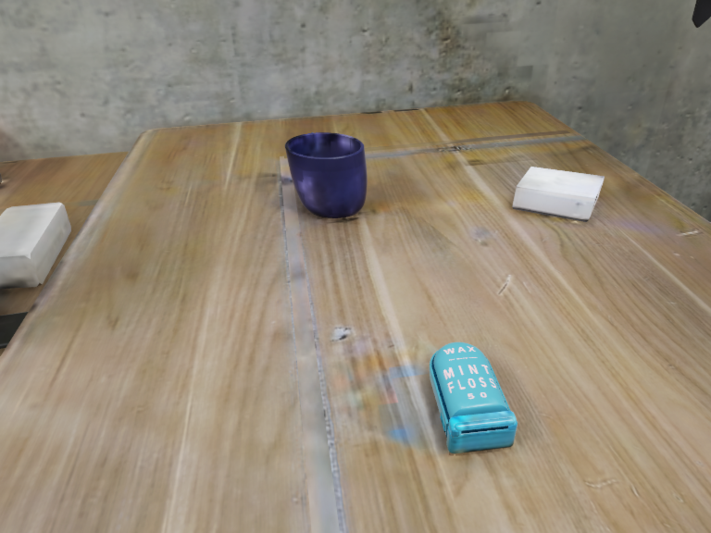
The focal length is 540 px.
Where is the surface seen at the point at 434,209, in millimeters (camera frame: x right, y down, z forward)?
(99, -71, 679)

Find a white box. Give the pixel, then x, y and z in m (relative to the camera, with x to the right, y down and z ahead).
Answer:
(540, 189), at (0.217, -0.091, 0.639)

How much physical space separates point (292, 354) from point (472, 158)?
48.7 centimetres

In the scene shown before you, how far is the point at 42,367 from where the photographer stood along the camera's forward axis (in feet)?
1.497

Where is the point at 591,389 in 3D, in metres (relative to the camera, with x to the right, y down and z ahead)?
(0.179, 0.093, 0.414)

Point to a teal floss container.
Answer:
(460, 379)

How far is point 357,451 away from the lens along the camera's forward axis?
0.373 meters

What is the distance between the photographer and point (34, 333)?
496 millimetres

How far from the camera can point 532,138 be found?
883 millimetres

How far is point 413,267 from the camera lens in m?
0.567

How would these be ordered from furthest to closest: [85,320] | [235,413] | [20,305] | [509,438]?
[20,305] > [85,320] > [235,413] > [509,438]

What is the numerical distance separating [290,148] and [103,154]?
20.31 inches

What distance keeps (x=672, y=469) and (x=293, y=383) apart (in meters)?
0.268

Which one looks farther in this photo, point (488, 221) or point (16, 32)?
point (16, 32)

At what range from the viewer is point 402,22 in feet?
3.172

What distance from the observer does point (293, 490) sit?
0.348 m

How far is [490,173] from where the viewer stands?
0.768 meters

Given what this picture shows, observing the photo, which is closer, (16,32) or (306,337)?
(306,337)

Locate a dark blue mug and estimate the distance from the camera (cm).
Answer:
(340, 190), 63.8 cm

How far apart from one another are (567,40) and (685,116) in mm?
328
